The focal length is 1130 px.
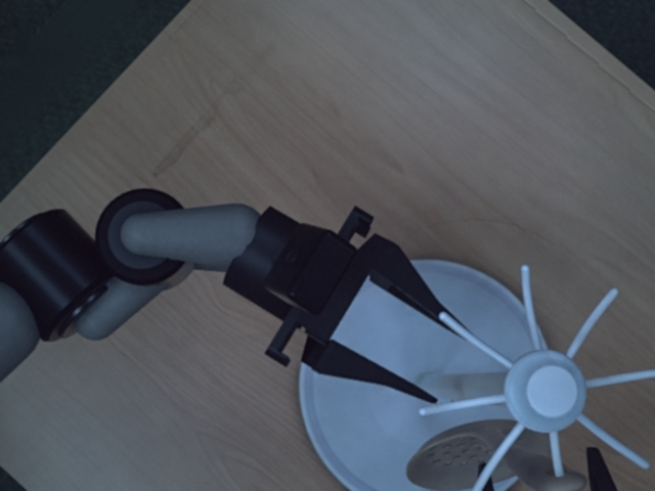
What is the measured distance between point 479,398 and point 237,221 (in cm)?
20.2

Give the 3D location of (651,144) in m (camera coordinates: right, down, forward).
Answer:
(0.276, -0.086, 0.962)

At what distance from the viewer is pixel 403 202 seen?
0.953 m

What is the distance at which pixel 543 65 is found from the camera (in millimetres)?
969

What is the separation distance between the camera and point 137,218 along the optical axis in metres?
0.649

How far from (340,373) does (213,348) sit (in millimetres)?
304

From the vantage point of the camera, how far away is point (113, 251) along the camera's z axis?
0.658 metres

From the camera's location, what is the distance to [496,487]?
2.999 ft

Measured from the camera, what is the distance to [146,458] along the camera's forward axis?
3.030ft

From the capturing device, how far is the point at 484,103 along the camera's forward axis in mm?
964

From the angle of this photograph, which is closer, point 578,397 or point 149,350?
point 578,397

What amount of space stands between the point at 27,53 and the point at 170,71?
0.689 metres

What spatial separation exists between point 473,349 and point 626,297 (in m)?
0.138

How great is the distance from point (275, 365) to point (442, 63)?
294 millimetres

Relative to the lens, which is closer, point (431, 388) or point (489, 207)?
point (431, 388)

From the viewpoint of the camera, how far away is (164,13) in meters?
1.589

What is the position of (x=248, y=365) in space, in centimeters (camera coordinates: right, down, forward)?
(-6.6, 9.9, 93.4)

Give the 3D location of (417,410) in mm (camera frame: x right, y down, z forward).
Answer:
(73, 135, 921)

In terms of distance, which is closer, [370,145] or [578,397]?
[578,397]

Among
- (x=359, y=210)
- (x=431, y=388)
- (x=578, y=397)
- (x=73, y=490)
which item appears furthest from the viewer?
(x=73, y=490)

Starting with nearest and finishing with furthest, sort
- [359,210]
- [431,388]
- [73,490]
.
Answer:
[359,210]
[431,388]
[73,490]

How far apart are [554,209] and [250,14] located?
1.012 ft

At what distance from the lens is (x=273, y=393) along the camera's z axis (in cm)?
93.2
